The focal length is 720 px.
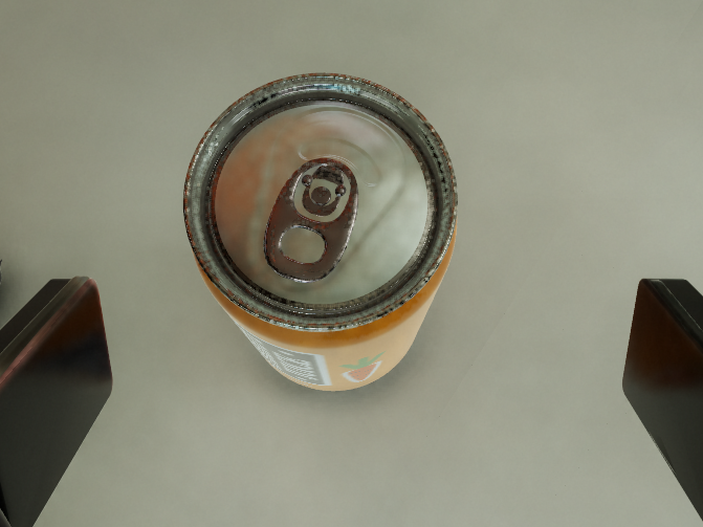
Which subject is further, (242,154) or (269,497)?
(269,497)

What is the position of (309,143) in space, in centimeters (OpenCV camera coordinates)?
(-0.8, -2.4, 14.5)

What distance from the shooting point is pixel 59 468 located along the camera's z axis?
0.330 feet

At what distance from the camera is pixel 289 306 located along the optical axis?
138 millimetres

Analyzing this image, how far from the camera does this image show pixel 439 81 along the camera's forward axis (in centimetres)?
26.3

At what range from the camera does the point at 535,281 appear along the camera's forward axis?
0.796 ft

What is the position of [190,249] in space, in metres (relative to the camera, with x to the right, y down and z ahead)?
(-0.055, -0.005, 0.246)

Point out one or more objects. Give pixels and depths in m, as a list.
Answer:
- orange can (355, 268): 0.139 m

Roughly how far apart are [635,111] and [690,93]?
0.022 m

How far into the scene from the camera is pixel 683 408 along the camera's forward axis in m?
0.095

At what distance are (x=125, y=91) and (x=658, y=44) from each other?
19.8cm

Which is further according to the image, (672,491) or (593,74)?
(593,74)

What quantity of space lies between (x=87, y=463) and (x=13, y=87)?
0.449 ft

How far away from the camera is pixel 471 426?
0.230 m

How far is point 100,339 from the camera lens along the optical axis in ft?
0.378

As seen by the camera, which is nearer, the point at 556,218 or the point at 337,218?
the point at 337,218

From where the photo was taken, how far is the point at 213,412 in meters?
0.231

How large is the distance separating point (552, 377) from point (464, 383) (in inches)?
1.14
